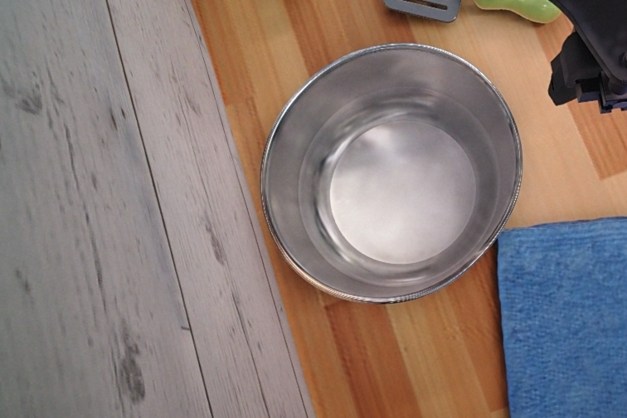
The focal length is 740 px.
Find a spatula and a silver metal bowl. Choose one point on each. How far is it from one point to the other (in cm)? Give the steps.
Spatula: at (518, 2), depth ~ 37.0 cm
Silver metal bowl: at (422, 199), depth ~ 36.8 cm
Difference across the image ~ 10.9 cm
Depth difference = 37.0 - 36.8 = 0.2 cm
Straight-line distance = sqrt(difference across the image**2 + depth difference**2) = sqrt(10.9**2 + 0.2**2) = 10.9 cm
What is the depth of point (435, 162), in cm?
37.2
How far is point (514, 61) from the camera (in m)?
0.381
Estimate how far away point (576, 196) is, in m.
0.359
